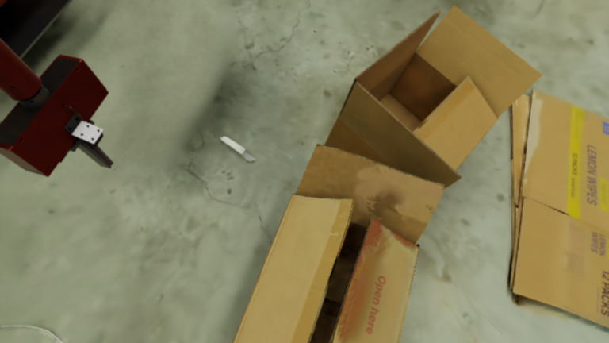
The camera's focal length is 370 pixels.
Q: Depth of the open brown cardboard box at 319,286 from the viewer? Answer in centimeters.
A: 66.8 cm from the camera.
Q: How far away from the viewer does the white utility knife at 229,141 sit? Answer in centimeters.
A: 106.4 cm or so.
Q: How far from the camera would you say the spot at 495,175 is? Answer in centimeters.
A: Roughly 119.7 cm from the viewpoint.
